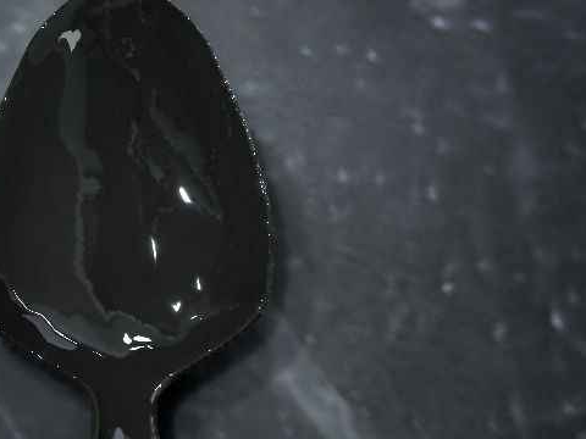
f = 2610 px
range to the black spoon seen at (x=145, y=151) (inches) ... 19.7
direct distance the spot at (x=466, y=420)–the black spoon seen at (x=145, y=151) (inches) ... 3.2
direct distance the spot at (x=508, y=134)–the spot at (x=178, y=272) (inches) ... 3.1
